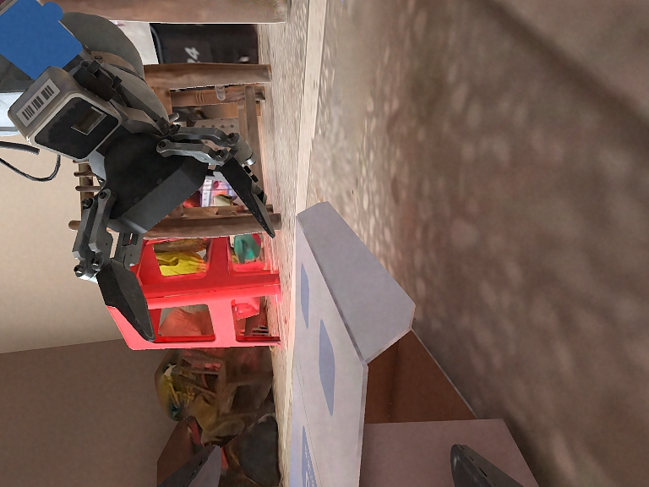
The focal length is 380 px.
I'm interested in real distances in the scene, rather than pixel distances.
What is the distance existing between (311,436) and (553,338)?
98 mm

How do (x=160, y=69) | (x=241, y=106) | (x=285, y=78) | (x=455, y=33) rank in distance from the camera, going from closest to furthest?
1. (x=455, y=33)
2. (x=285, y=78)
3. (x=160, y=69)
4. (x=241, y=106)

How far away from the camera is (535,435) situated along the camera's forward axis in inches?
4.47

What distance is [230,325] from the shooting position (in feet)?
3.915

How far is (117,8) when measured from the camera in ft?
1.573

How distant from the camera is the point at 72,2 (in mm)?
468

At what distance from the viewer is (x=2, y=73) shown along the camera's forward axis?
0.351 m

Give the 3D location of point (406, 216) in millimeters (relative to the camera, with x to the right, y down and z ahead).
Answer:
(41, -14, 193)

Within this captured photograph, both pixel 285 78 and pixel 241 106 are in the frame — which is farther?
pixel 241 106

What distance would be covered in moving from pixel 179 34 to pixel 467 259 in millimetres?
1260

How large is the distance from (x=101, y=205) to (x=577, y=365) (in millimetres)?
268

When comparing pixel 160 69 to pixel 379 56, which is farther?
pixel 160 69

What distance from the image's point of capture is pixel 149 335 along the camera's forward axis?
0.219m

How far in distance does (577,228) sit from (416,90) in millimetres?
103

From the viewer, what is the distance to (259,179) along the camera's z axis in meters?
0.868

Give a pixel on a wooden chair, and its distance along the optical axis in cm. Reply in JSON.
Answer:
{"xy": [156, 79], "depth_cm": 79.4}

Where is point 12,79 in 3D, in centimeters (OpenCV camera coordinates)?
(-28.5, -14.9, 34.8)

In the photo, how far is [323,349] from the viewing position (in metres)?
0.118
